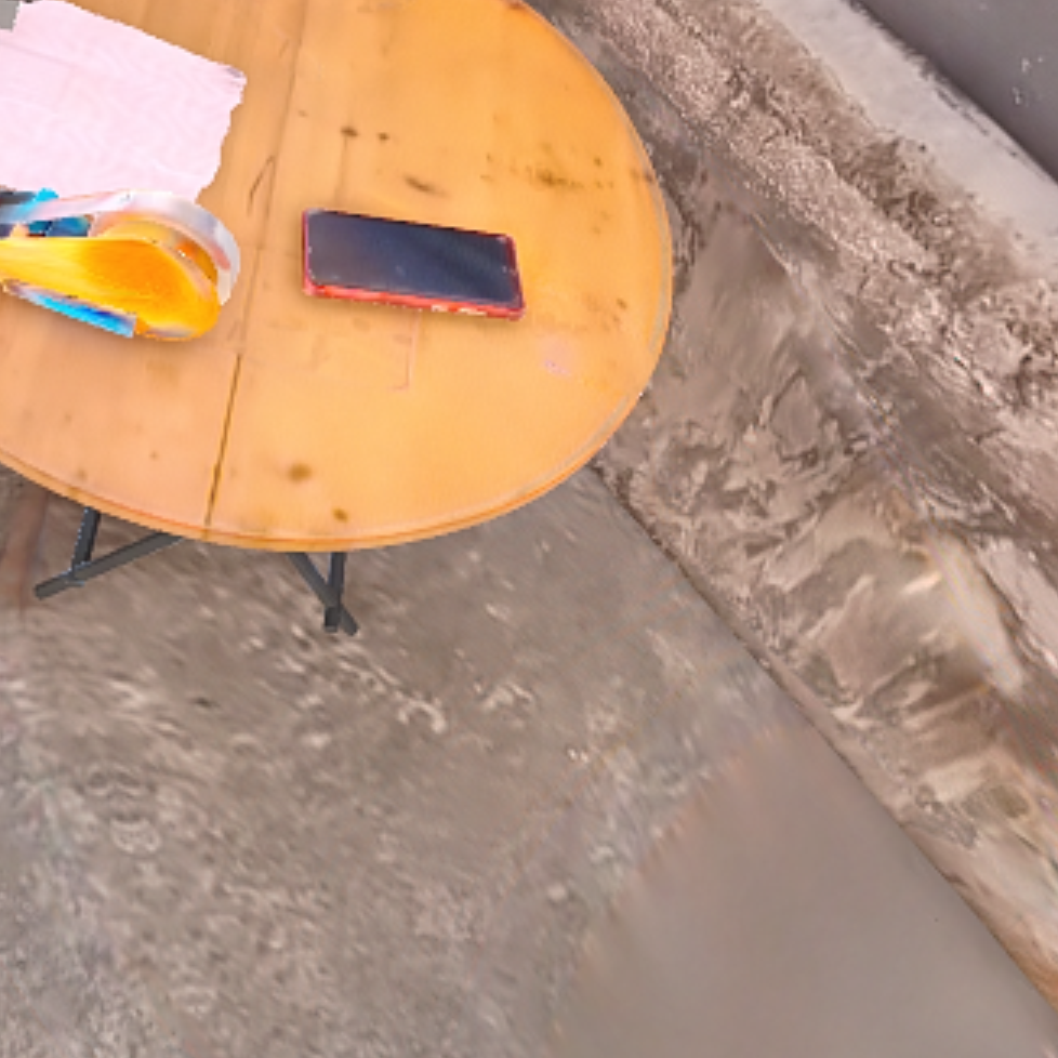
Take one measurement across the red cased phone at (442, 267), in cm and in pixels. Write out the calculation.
Physical span ≈ 17.0 cm
Endpoints: (302, 250), (522, 277)
Span in pixels = sqrt((522 - 302)^2 + (277 - 250)^2) = 222 px
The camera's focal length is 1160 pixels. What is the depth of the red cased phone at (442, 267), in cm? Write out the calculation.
Depth = focal length * physical span / span in pixels = 1160 * 17.0 / 222 = 88.8 cm
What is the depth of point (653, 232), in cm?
97.5
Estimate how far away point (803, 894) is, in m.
1.28
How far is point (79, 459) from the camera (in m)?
0.71
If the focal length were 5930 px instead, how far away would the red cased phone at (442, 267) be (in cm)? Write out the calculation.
Depth = focal length * physical span / span in pixels = 5930 * 17.0 / 222 = 454.1 cm
